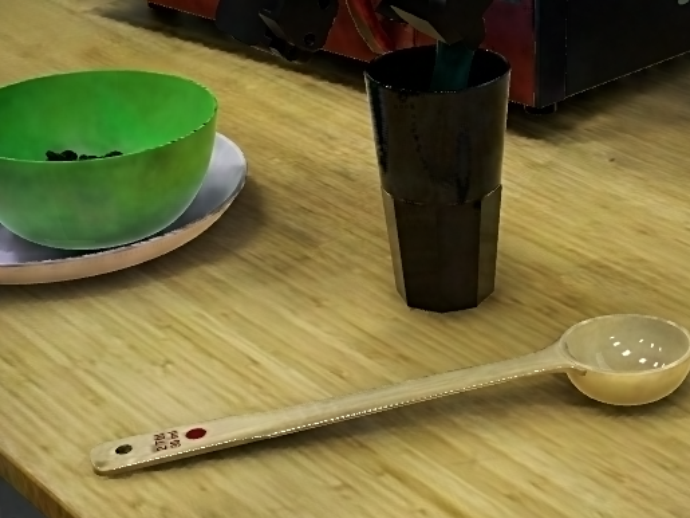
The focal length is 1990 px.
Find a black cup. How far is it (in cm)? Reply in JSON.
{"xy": [429, 146], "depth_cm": 102.1}
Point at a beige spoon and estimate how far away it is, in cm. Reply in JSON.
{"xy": [655, 344], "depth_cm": 100.0}
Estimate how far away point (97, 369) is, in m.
1.030
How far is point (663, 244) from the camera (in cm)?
114.6
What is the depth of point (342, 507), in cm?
89.9
